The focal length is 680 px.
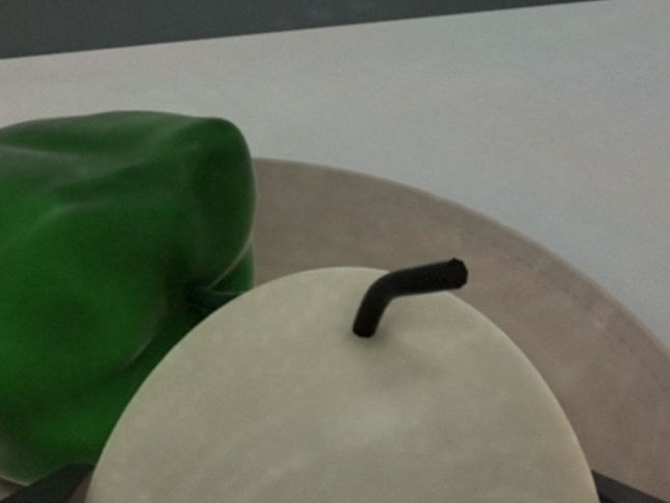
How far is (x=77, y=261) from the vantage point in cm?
11.8

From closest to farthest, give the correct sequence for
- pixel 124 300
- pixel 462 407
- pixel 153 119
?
pixel 462 407 < pixel 124 300 < pixel 153 119

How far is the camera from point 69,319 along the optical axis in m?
0.119

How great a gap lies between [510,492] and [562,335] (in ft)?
0.399

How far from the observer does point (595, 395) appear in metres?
0.168

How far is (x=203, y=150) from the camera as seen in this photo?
138 mm

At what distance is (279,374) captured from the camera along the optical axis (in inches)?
2.69

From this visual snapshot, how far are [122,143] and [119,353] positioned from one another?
4.5 centimetres

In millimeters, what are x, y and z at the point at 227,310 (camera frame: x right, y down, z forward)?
(-13, 7, 82)

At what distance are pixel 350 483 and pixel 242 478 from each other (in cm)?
1.1

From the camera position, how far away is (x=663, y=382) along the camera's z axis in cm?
15.6

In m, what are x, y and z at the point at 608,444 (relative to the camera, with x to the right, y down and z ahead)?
(0.062, 0.044, 0.159)

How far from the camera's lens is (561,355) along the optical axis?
0.179 meters

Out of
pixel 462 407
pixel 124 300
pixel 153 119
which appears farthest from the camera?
pixel 153 119

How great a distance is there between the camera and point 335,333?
73 mm

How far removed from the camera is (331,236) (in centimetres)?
22.0

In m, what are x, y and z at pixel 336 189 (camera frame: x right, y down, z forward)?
(0.000, -0.020, 0.221)

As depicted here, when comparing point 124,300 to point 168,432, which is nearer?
point 168,432

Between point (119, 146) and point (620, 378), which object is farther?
point (620, 378)

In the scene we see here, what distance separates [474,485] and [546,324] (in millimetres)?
128

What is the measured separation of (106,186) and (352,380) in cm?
7.6
